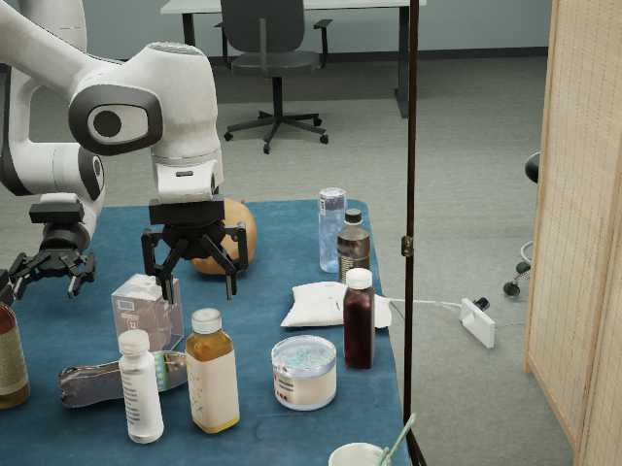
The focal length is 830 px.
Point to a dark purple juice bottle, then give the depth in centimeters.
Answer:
(361,350), 132.2 centimeters

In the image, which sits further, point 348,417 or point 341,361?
point 341,361

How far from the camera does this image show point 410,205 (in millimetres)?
1660

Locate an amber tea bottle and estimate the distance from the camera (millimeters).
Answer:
(201, 352), 1144 millimeters

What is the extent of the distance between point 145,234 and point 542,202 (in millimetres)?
1590

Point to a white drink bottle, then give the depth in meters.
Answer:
(135, 399), 1.156 meters

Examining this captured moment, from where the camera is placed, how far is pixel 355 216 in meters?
1.500

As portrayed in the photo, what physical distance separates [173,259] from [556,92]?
1476 mm

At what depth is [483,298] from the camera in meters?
2.891

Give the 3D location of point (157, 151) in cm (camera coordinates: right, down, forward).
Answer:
(-18.9, -10.0, 102.3)

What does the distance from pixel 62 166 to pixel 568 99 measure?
1.306m

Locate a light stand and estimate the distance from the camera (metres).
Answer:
(406,247), 1.686 metres

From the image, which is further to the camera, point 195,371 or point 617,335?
point 617,335

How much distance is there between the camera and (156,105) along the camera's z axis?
0.984 metres

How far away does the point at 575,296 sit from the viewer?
2.163 meters

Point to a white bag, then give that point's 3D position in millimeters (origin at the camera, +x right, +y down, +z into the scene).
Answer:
(321,310), at (18, 136, 1461)

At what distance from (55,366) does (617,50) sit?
135.8cm

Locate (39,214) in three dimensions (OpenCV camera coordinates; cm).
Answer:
(-48.4, -3.4, 148.1)

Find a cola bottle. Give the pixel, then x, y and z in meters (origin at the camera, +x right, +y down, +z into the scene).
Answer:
[89, 383], at (-0.332, 0.227, 1.245)

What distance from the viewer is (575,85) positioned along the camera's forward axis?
82.48 inches

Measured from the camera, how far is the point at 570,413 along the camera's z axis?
88.32 inches

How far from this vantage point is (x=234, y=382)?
1.190m
